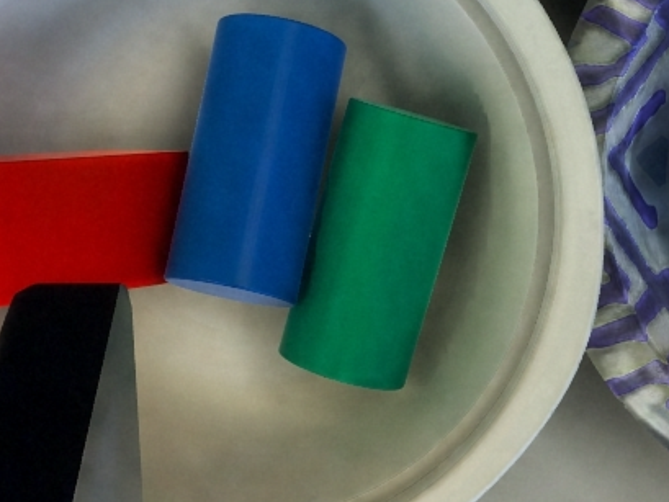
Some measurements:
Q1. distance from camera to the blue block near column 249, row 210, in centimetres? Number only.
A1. 35.1

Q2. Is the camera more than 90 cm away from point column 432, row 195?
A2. no

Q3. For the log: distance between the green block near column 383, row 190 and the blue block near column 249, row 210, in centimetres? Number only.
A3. 2.9

